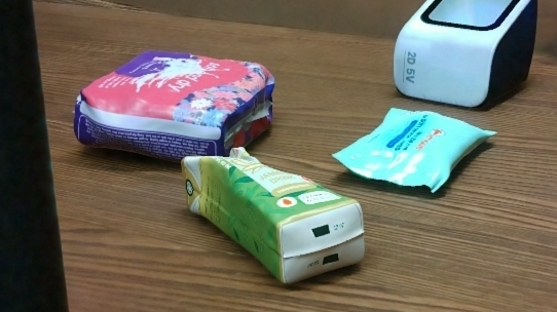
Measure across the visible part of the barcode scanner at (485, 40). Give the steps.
Real size ≈ 11.9 cm
Edges: (400, 30), (534, 46)
Apparent size = √((534 − 400)² + (46 − 30)²) = 135 px
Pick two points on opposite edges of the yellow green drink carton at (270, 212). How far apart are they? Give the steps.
Real size ≈ 5.0 cm
Edges: (251, 253), (289, 173)
Apparent size = √((289 − 251)² + (253 − 173)²) = 89 px
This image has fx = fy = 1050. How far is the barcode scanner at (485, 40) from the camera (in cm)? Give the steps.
Depth = focal length × real size / apparent size = 1050 × 11.9 / 135 = 92.6 cm
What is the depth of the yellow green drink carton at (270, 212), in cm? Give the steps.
Depth = focal length × real size / apparent size = 1050 × 5.0 / 89 = 59.0 cm
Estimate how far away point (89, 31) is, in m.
1.136
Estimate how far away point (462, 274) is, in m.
0.581
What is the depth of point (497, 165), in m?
0.742
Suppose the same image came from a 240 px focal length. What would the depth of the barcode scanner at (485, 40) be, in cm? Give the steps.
Depth = focal length × real size / apparent size = 240 × 11.9 / 135 = 21.2 cm
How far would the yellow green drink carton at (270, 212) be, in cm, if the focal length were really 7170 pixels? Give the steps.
Depth = focal length × real size / apparent size = 7170 × 5.0 / 89 = 402.8 cm
